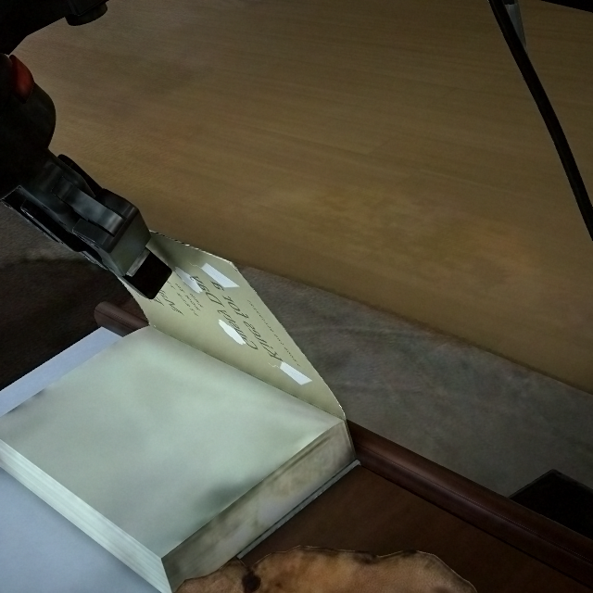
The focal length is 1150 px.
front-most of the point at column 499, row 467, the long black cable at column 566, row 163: the long black cable at column 566, row 163
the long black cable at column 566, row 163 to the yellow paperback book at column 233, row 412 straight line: 0.25 metres
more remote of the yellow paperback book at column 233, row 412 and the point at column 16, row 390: the point at column 16, row 390
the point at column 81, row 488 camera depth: 0.67 metres
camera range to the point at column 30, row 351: 1.72 metres
